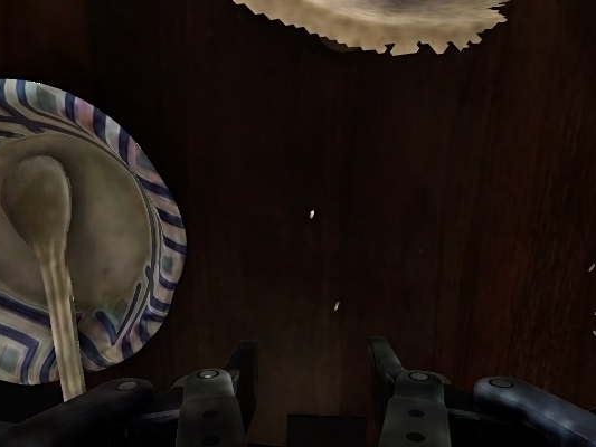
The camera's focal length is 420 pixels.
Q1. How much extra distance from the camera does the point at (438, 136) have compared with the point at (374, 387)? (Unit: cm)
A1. Roughly 8.5 cm.

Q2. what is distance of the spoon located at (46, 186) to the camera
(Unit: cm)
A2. 22.3 cm, roughly.

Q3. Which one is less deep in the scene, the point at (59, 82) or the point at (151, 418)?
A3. That would be the point at (151, 418).

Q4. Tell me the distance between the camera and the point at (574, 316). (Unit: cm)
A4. The depth is 24.3 cm.

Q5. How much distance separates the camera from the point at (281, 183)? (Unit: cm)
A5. 22.8 cm, roughly.

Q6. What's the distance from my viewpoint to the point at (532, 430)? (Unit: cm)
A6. The point at (532, 430) sits about 9.9 cm away.

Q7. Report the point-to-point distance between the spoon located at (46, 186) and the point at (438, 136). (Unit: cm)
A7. It comes to 20.8 cm.

